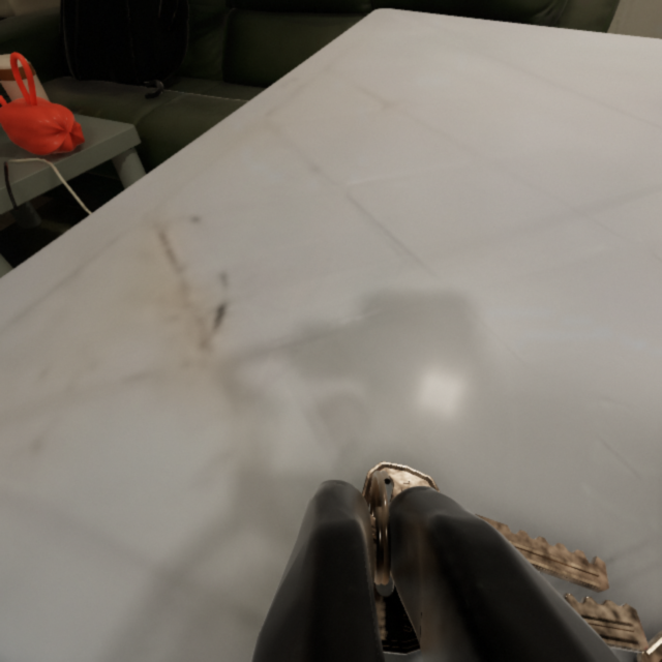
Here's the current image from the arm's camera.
the depth at the point at (26, 120)? Use millimetres. -> 846 mm
the depth at the red plastic bag at (55, 134)? Use millimetres. -> 878 mm
the depth at the point at (605, 248)? Use millimetres. -> 207 mm
the depth at the point at (194, 252)? Use millimetres. -> 203 mm
